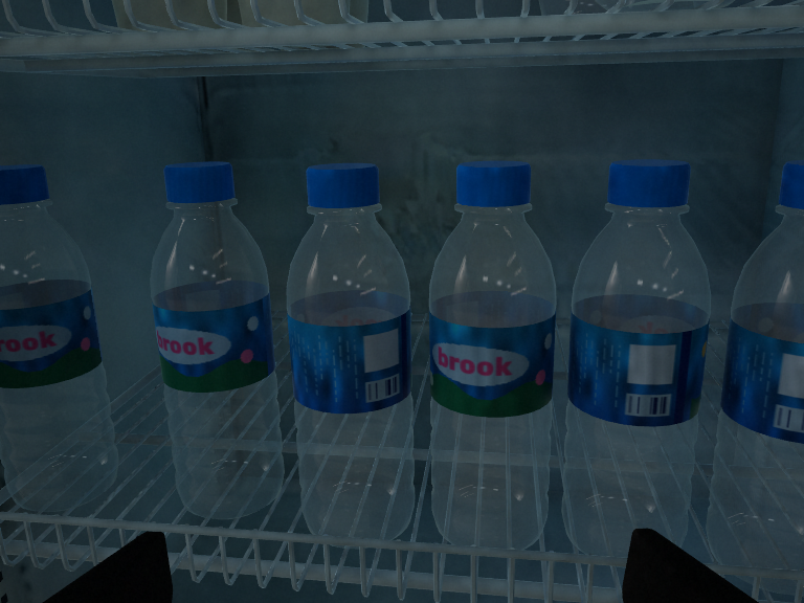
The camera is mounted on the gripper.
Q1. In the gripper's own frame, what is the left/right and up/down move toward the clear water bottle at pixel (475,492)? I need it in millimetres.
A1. right by 33 mm, then down by 110 mm

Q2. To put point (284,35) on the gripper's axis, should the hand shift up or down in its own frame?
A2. up

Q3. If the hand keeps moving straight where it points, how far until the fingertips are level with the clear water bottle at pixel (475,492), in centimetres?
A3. ~15.4 cm

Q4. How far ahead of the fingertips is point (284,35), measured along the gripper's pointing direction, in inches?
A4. ~7.0 in

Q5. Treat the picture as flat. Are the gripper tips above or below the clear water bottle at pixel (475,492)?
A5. below

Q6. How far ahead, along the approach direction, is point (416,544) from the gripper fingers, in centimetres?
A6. ~12.5 cm

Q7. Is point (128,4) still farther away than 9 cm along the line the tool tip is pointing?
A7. yes

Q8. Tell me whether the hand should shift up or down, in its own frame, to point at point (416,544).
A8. down

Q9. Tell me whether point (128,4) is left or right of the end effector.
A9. left

